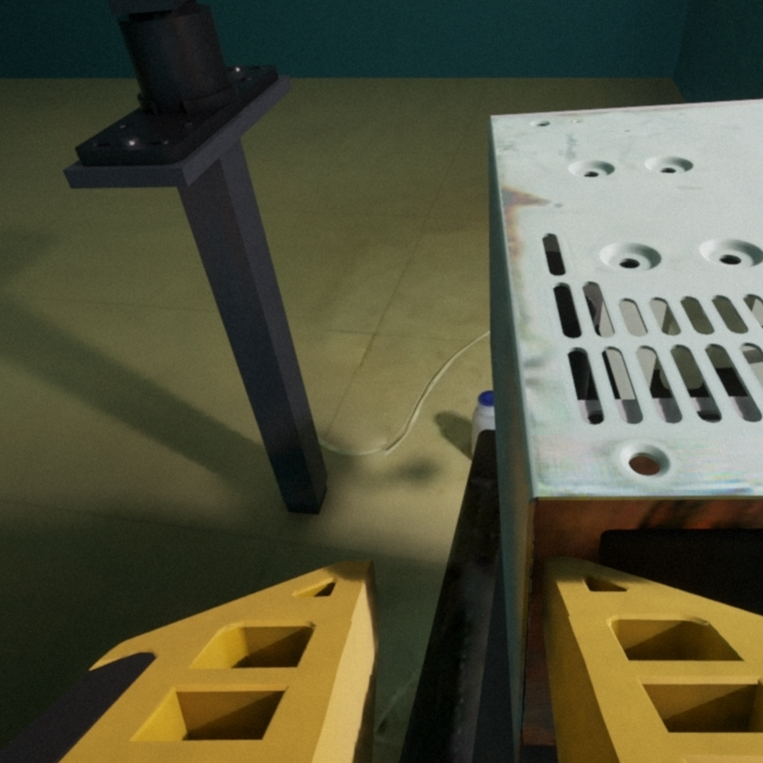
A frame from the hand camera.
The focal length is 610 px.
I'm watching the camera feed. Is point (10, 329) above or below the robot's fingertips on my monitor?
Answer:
Point (10, 329) appears above the robot's fingertips in the shot.
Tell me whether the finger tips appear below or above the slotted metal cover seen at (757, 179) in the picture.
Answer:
In the picture, the finger tips are below the slotted metal cover seen at (757, 179).
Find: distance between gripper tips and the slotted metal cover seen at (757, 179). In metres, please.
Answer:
The gap is 0.108 metres.
